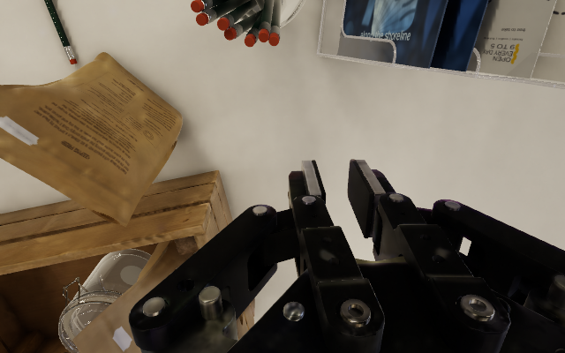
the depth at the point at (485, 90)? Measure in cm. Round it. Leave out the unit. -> 41
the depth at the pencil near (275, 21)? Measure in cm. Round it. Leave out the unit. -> 22
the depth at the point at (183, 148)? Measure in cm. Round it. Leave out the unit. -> 41
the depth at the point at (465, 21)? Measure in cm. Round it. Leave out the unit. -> 22
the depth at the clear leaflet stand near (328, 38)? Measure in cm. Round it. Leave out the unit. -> 35
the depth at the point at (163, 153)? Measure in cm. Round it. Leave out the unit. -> 33
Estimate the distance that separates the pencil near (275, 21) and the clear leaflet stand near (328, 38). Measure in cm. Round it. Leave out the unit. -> 14
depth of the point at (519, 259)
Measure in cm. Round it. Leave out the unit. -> 10
